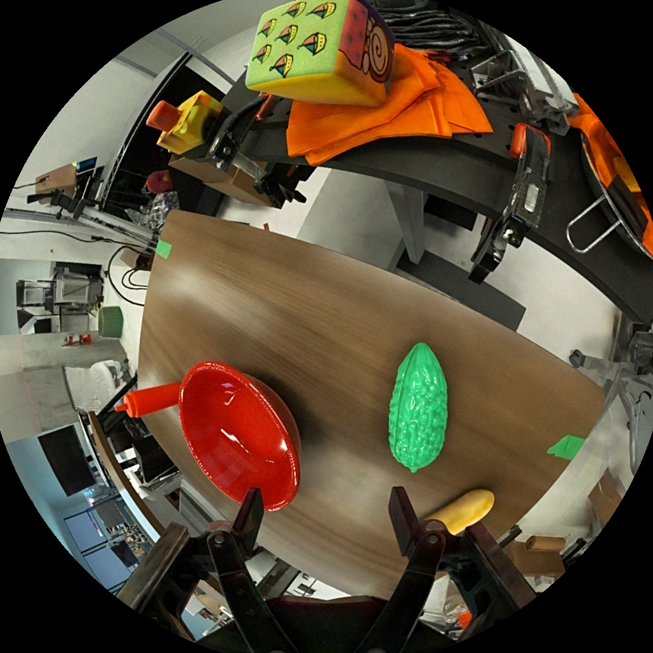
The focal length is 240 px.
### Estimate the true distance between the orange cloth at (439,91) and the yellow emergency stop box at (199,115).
0.265m

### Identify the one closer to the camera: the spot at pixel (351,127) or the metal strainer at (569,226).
The metal strainer at (569,226)

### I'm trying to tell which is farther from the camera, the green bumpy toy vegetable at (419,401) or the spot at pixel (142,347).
The spot at pixel (142,347)

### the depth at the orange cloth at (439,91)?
0.105m

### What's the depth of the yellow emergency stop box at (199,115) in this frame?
0.176m

